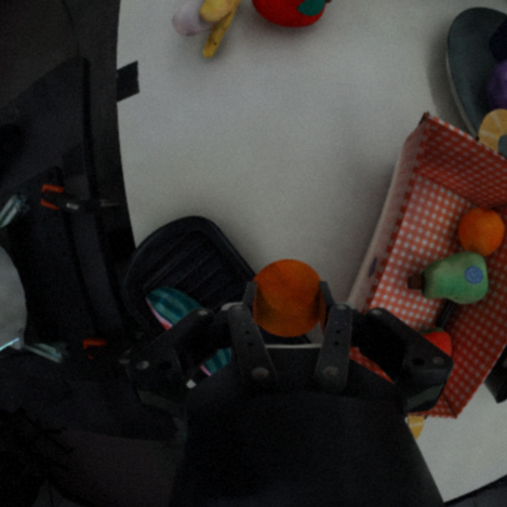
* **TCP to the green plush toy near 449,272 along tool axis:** 4.7cm
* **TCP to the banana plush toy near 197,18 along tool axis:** 7.0cm
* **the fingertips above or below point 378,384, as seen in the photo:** above
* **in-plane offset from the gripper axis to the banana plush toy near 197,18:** left by 8.3cm, then up by 24.2cm
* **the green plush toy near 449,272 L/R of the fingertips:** right
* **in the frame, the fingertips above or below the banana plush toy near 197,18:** below
